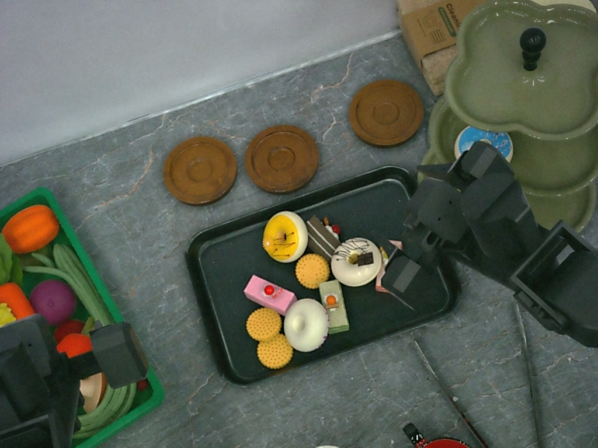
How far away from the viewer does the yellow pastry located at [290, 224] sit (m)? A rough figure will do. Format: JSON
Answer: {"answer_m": 1.2}
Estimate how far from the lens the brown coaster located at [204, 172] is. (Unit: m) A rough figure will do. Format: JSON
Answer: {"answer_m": 1.3}
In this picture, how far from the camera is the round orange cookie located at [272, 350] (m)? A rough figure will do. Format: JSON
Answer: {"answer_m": 1.2}
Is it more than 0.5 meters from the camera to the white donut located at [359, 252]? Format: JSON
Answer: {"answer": true}
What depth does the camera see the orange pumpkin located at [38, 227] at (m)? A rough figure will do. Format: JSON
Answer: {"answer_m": 1.2}
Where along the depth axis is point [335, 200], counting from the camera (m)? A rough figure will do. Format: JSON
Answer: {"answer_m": 1.3}
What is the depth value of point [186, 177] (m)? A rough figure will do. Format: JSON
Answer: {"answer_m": 1.3}
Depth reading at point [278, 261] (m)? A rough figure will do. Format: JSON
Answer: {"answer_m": 1.2}
